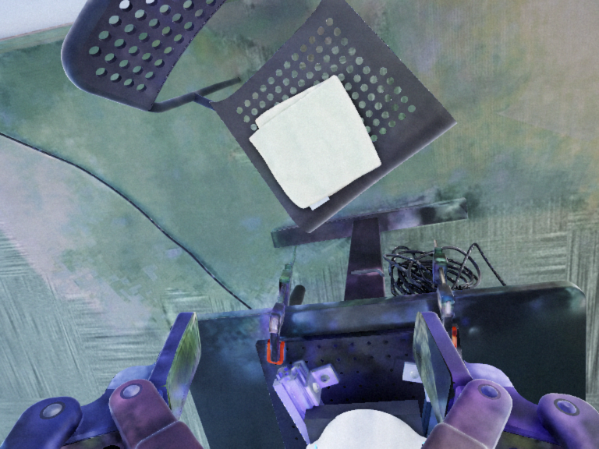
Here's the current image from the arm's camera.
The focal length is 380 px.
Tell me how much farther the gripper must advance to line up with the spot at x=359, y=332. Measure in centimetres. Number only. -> 33.0
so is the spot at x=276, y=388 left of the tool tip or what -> Yes.
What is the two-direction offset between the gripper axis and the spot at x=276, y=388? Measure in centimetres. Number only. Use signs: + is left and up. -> 3.7, -33.3
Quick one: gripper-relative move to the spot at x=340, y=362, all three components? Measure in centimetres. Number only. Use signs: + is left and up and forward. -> -5.9, -30.8, 32.2
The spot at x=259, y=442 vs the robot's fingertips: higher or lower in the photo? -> Lower.
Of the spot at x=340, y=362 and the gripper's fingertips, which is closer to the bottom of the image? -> The spot at x=340, y=362.
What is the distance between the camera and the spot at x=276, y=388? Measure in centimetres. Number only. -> 56.4
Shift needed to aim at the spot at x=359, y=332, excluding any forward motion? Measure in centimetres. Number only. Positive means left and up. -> -8.5, -25.8
